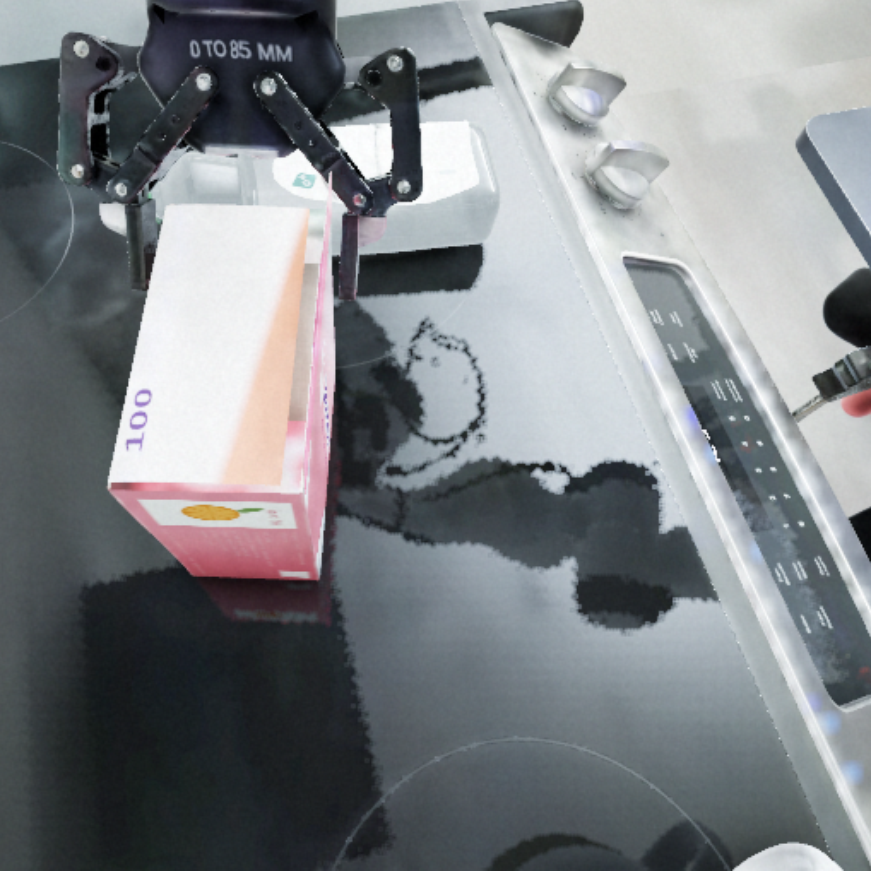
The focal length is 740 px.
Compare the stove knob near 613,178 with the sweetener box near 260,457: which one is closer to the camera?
the sweetener box
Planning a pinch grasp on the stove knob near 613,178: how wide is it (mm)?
approx. 49 mm
